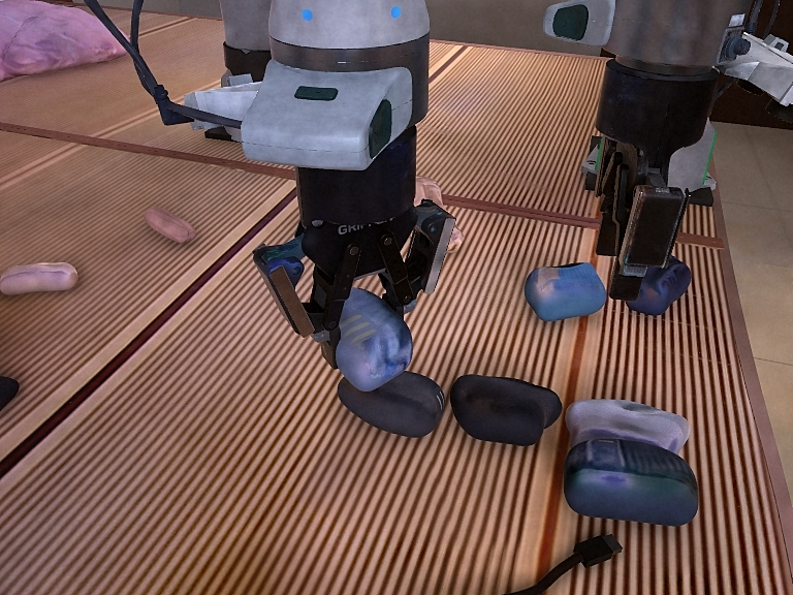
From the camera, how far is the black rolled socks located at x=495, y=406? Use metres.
roughly 0.510 m
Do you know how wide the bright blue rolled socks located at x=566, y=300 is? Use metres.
roughly 0.054 m
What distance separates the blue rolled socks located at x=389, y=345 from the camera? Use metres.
roughly 0.451 m
